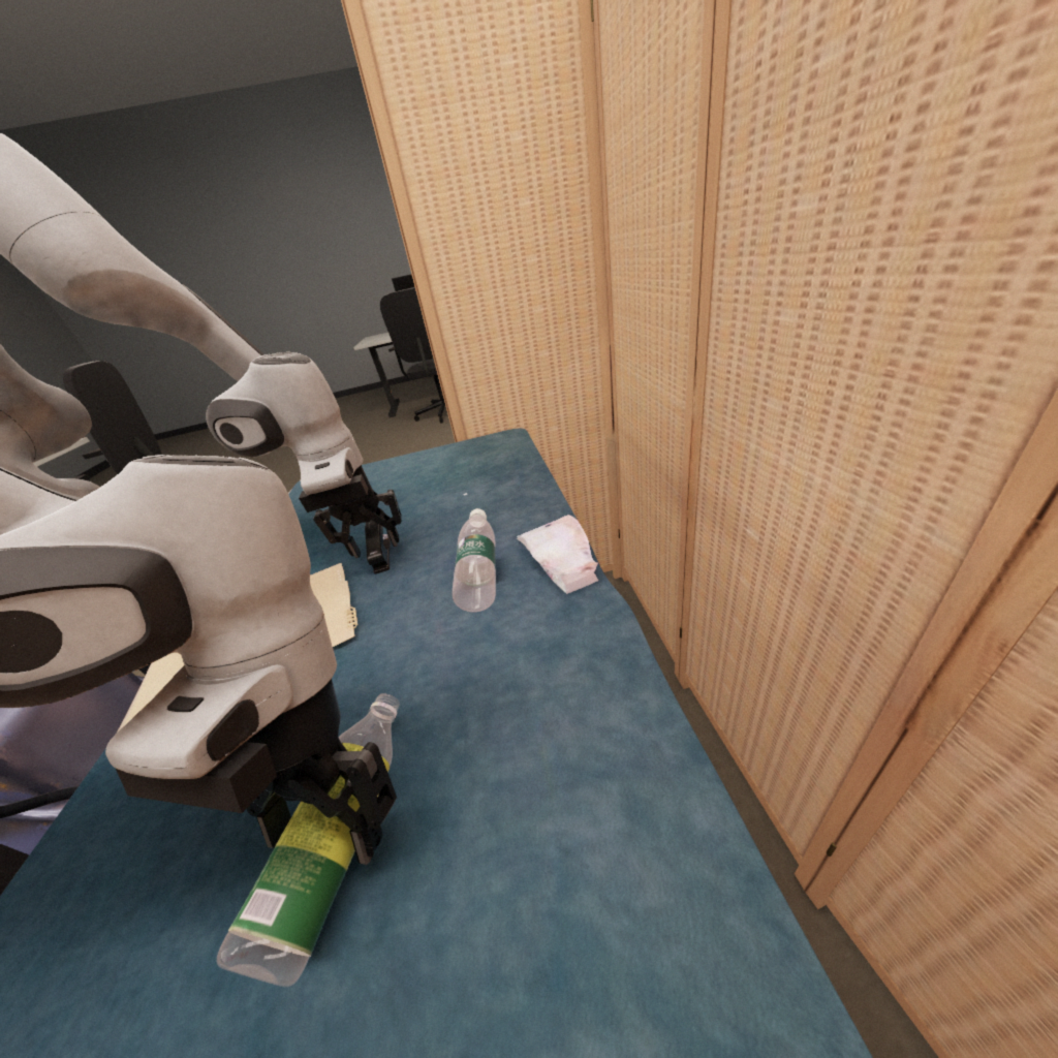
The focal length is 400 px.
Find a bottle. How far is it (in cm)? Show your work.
Pixel: (312, 884)
Opposite edges: (256, 881), (326, 916)
Size in pixels = √((326 − 256)² + (916 − 881)²) = 78 px
Real size ≈ 6.0 cm
Distance = focal length × real size / size in pixels = 400 × 6.0 / 78 = 30.8 cm
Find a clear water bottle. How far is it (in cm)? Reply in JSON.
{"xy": [470, 561], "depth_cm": 57.9}
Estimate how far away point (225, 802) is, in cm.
23.0
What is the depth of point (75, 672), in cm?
20.5
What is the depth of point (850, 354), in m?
0.434
